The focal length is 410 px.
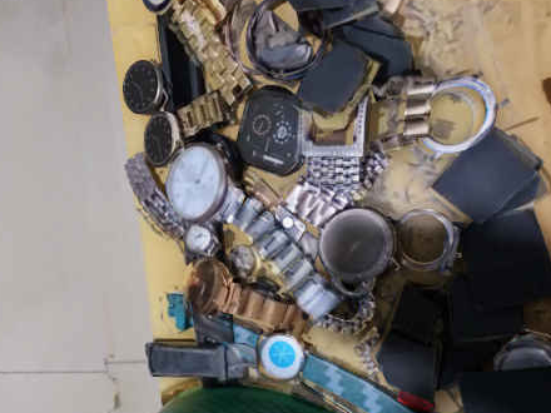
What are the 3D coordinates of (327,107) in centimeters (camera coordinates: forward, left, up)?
(22.6, -2.7, 5.2)

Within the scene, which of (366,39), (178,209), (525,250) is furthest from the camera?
(178,209)

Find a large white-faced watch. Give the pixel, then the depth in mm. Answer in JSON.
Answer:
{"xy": [195, 189], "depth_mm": 249}

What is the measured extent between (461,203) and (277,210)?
0.099 m

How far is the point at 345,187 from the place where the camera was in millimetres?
234

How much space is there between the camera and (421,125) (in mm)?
221

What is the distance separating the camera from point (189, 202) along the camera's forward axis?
0.825 feet

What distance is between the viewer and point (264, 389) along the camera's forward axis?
0.251 metres

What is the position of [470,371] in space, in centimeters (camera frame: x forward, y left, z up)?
(21.7, -10.3, -8.8)

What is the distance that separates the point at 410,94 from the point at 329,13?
65 millimetres

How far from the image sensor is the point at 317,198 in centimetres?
23.8

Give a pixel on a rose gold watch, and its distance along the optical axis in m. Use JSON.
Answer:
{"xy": [221, 293], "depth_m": 0.244}

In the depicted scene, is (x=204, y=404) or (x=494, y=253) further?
(x=204, y=404)

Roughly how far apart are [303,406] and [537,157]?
18.3 cm

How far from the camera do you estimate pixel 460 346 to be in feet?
0.719

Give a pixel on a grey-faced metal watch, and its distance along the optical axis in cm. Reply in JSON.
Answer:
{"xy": [346, 244], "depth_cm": 23.1}

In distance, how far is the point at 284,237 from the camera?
0.241 m

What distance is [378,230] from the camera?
0.226m

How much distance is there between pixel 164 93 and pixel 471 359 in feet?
0.782

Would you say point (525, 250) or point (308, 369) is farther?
point (308, 369)
